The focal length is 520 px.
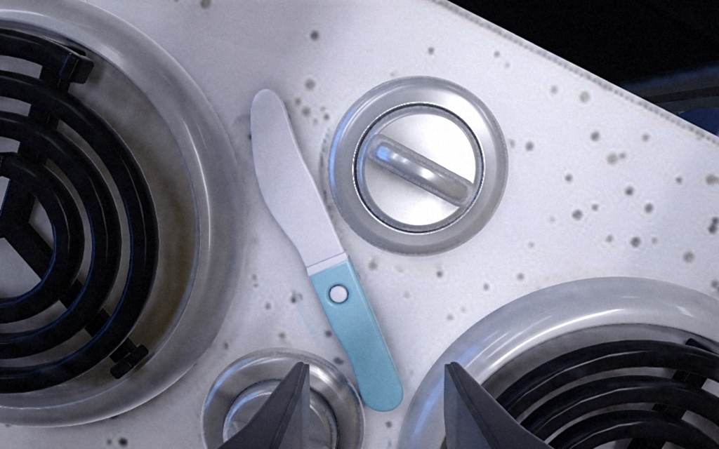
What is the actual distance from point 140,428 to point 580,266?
0.156 meters

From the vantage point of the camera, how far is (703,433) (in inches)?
5.99

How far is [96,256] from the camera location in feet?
0.481

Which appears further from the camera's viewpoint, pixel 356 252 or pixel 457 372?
pixel 356 252

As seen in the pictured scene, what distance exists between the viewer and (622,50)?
379 mm

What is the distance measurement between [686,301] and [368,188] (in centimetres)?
10.1

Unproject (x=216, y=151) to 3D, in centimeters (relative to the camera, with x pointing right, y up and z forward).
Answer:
(-4.2, 2.2, 15.3)

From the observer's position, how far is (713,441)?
15.2cm

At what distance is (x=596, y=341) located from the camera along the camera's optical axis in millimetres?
164

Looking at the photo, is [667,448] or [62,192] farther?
[667,448]

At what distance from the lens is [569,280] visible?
0.541 ft

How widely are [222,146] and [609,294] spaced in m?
0.124

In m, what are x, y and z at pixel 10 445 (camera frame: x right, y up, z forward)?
(-0.121, -0.077, 0.180)

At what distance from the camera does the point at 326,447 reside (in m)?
0.163

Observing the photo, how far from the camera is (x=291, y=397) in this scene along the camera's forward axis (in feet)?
0.294

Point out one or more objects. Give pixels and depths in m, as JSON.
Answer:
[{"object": "dial", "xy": [401, 179], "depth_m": 0.150}, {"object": "blue handled knife", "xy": [357, 328], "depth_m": 0.163}]

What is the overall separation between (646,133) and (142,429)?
7.47 inches

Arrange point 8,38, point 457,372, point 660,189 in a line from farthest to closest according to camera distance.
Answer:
1. point 660,189
2. point 8,38
3. point 457,372
